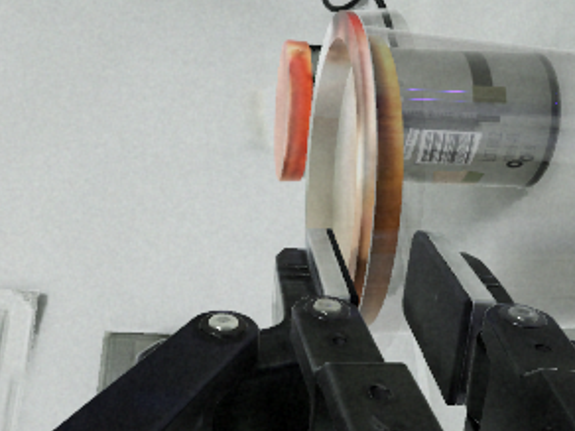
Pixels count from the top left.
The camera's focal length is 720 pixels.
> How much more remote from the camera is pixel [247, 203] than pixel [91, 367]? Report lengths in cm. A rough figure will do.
9
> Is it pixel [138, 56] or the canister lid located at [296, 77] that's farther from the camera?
pixel [138, 56]
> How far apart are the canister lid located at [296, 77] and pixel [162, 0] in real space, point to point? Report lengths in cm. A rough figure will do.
46
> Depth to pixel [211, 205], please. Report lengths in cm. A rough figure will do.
63
